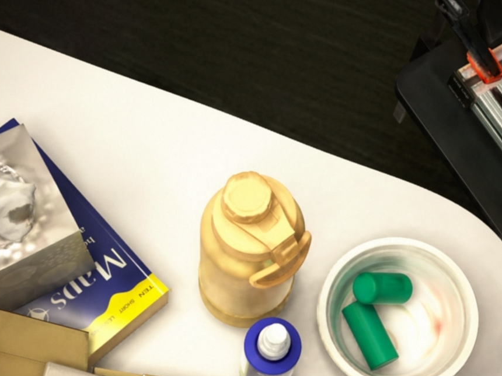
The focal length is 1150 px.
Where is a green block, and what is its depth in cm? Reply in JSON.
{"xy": [370, 345], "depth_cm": 111.6}
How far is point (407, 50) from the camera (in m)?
2.12
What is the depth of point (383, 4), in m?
2.15
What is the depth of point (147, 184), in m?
1.19
